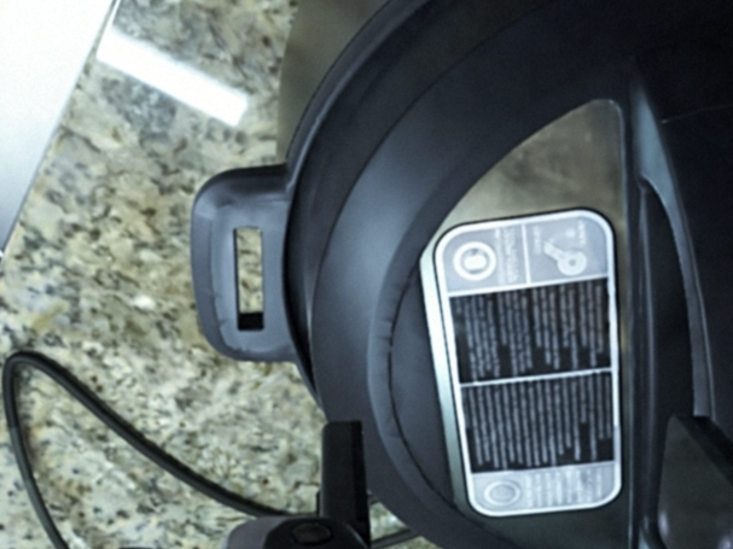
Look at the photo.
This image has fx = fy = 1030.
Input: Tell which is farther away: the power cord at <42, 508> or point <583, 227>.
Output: the power cord at <42, 508>
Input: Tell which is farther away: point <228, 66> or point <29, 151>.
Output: point <29, 151>
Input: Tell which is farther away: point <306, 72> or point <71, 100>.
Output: point <71, 100>
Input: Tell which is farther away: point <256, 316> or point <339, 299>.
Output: point <256, 316>
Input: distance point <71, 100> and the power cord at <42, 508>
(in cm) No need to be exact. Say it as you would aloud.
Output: twenty-six centimetres
